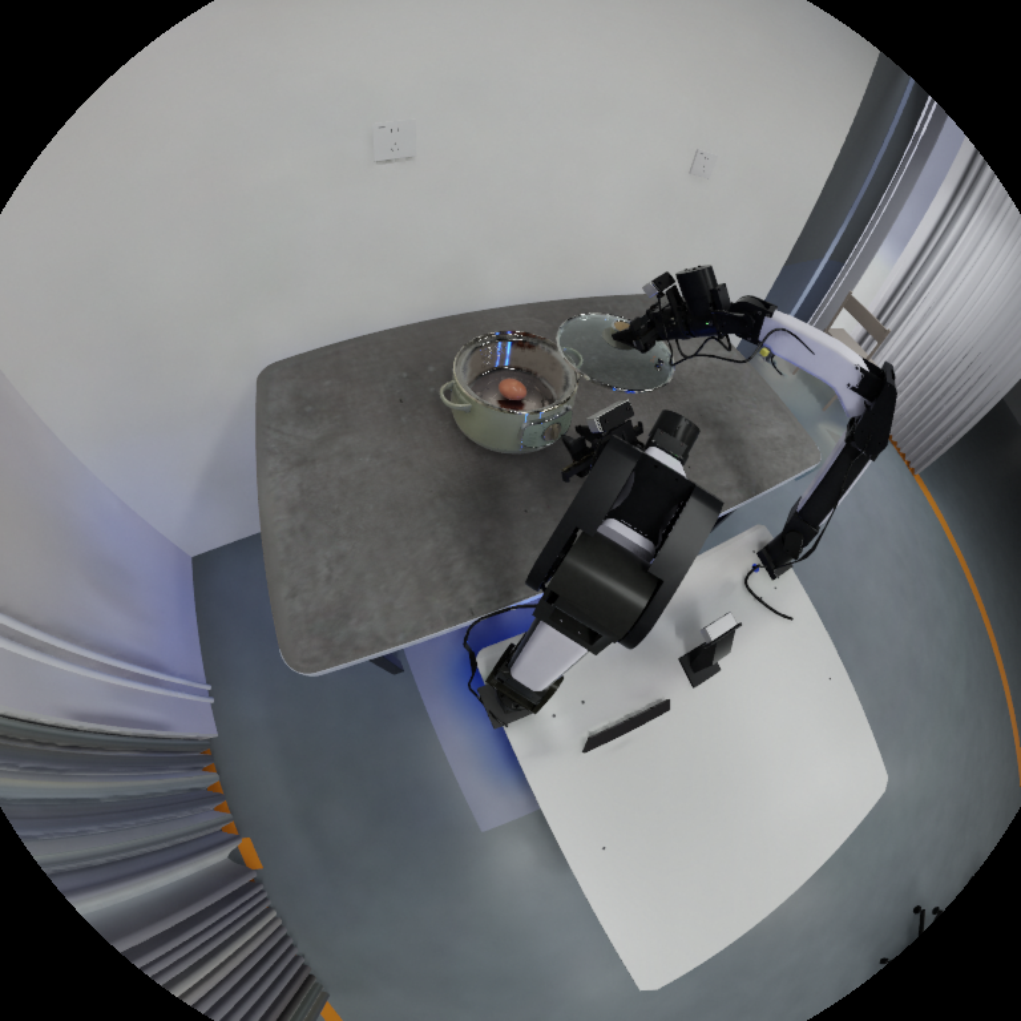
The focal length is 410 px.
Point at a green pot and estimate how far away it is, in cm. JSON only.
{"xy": [545, 422], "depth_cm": 69.3}
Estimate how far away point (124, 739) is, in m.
0.595
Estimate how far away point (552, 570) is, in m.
0.259
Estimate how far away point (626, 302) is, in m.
1.137
